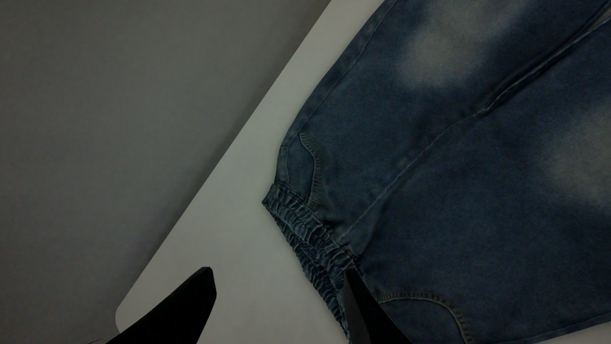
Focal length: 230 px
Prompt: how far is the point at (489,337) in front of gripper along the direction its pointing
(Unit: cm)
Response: about 6.5 centimeters

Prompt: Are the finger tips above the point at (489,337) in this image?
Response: yes

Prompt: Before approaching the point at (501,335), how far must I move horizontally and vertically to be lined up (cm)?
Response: right by 20.5 centimeters; down by 13.0 centimeters

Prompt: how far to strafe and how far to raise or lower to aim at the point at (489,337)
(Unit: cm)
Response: right by 19.6 centimeters; down by 13.5 centimeters

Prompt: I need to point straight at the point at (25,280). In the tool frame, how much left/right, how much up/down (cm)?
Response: left by 38.3 centimeters; down by 15.9 centimeters

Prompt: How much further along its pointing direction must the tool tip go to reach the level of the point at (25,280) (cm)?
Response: about 16.2 centimeters

